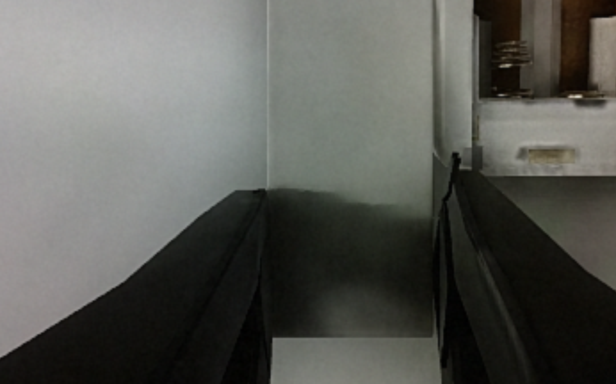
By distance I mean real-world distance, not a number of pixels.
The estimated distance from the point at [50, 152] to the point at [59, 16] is 1 in.
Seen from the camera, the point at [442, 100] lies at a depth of 4 in.
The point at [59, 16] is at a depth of 5 in.
